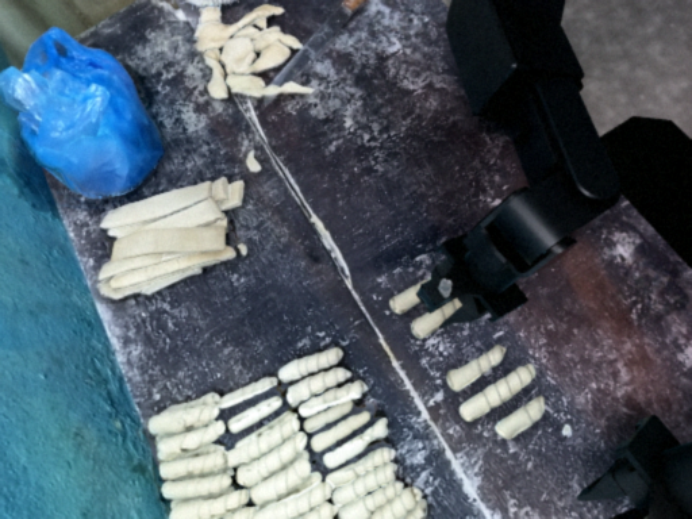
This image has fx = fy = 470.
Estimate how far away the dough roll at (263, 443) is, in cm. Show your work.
True span ≈ 9.8 cm
Edges: (227, 463), (299, 424)
Apparent span = √((299 − 227)² + (463 − 424)²) = 82 px
Depth = focal length × true span / apparent span = 470 × 9.8 / 82 = 56.2 cm
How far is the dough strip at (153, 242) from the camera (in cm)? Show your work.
True span ≈ 16.6 cm
Edges: (113, 247), (225, 235)
Apparent span = √((225 − 113)² + (247 − 235)²) = 113 px
Depth = focal length × true span / apparent span = 470 × 16.6 / 113 = 69.0 cm
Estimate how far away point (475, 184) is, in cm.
65.6
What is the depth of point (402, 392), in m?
0.591
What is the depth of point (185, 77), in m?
0.801
